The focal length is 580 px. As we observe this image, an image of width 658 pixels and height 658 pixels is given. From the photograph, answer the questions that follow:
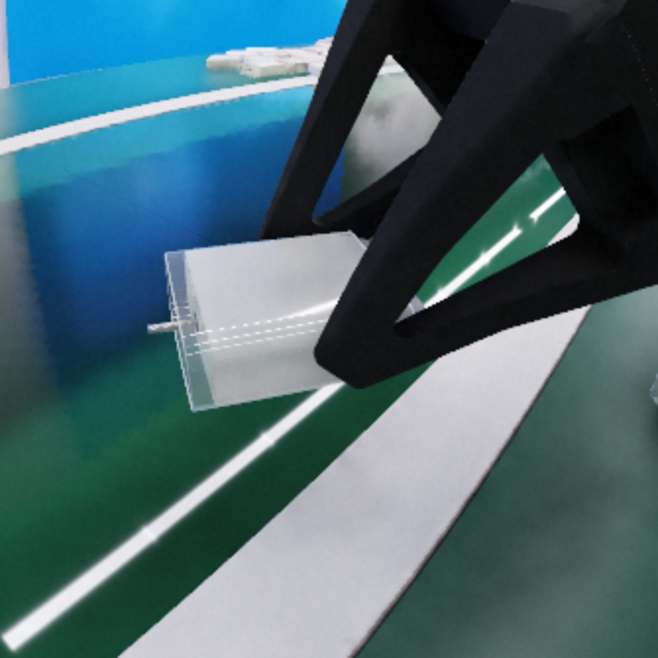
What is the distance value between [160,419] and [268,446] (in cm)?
3.9

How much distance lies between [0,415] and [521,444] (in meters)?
0.180

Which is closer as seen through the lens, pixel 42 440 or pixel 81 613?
pixel 81 613

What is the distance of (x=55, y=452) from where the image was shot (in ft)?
0.563

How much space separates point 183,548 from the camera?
148mm

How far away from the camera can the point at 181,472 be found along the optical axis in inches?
6.73

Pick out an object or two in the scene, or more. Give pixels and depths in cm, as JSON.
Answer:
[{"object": "white rectangular box", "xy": [287, 287], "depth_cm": 12.0}]

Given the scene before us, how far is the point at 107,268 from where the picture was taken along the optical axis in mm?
271

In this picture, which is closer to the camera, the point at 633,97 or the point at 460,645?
the point at 633,97

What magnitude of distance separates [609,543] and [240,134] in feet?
1.410

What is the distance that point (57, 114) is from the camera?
52.4 cm

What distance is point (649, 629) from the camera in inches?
4.77

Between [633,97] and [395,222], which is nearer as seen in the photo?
[633,97]

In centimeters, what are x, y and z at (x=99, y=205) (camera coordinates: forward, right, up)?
(33.4, -14.4, 7.4)

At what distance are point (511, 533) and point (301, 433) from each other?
7.5 cm

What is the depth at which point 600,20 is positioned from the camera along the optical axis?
6.6 centimetres

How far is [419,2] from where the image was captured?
0.120 metres

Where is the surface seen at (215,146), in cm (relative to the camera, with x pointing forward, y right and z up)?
(44.1, -9.4, 14.5)
